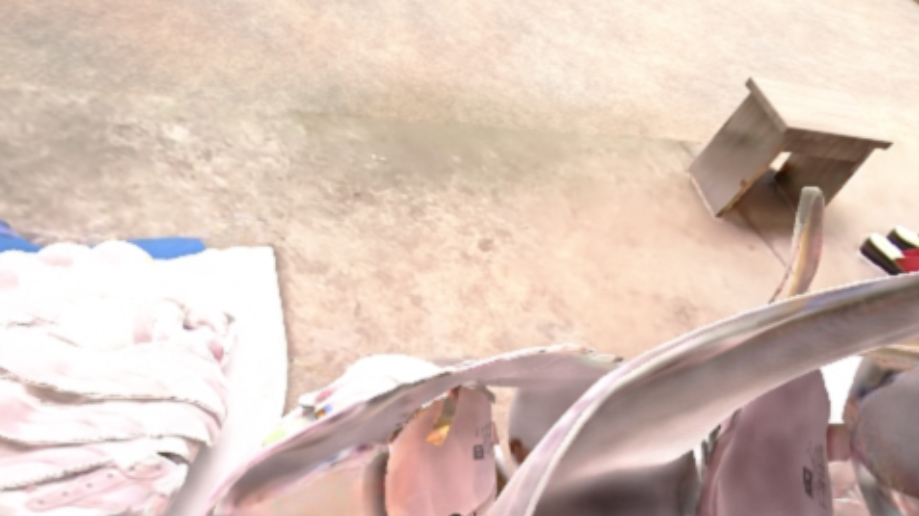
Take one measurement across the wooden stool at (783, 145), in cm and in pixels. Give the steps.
Physical span ≈ 37.1 cm
Edge pixels: (712, 212), (841, 92)
Span in pixels = √((841 − 712)² + (212 − 92)²) = 176 px
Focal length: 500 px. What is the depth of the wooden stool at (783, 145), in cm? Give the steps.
Depth = focal length × physical span / span in pixels = 500 × 37.1 / 176 = 105.4 cm
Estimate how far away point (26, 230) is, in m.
0.73
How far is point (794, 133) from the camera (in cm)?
98.2
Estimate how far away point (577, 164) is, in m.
1.16
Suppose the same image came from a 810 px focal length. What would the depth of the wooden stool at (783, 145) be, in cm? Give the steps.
Depth = focal length × physical span / span in pixels = 810 × 37.1 / 176 = 170.7 cm
